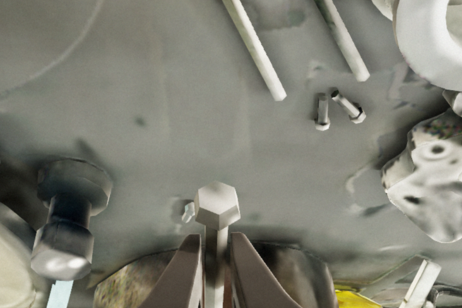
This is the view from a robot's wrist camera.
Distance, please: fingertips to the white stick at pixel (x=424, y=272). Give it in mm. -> 182 mm
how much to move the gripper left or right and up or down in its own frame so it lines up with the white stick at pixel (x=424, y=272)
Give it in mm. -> 114 mm right and 104 mm down
